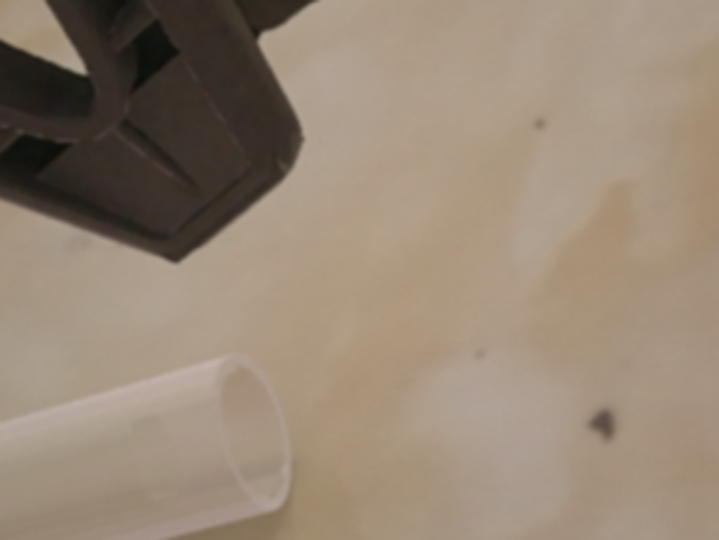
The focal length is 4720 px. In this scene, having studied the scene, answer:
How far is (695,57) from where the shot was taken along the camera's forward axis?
1.508ft

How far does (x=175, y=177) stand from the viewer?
344 millimetres

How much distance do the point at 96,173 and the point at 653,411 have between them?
0.321 feet

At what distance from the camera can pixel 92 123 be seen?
34.1 centimetres

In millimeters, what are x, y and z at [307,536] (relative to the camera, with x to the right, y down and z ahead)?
(-5, 25, 440)

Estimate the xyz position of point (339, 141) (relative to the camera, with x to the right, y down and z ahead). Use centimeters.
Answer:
(-0.2, -1.3, 47.7)

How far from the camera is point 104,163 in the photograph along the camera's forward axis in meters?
0.345

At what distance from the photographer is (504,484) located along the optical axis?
43.2 centimetres

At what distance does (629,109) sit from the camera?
0.459 meters

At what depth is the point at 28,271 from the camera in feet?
1.599

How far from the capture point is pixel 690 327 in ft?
1.426

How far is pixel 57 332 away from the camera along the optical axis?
47.8cm

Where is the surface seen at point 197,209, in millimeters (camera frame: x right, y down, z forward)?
(-12, -4, 346)
